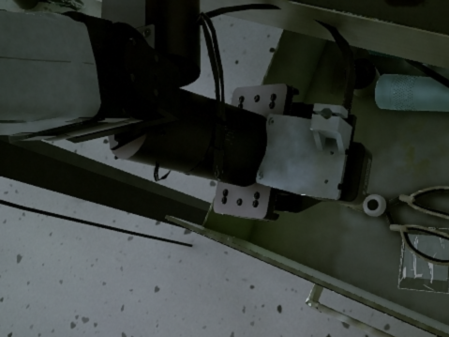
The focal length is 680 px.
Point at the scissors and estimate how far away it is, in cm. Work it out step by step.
Position in the image: (404, 237)
Edge pixels: (418, 257), (429, 228)
Apparent size = sqrt((429 - 418)^2 + (257 - 228)^2) = 31 px
Actual size: about 3.1 cm
Distance from the camera = focal length * actual size / apparent size = 680 * 3.1 / 31 = 68.0 cm
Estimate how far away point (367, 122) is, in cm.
74.8
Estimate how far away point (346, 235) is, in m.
0.73
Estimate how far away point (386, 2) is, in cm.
43.8
